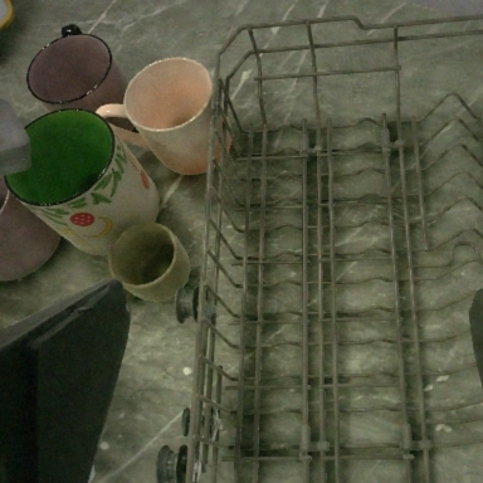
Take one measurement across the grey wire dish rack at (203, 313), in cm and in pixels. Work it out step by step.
Physical size ≈ 40.3 cm
Opposite edges: (395, 22), (395, 459)
Size in the image = 459 - 22 = 437 px
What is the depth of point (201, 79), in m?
0.581
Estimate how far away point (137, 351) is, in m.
0.543
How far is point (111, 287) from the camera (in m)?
0.141
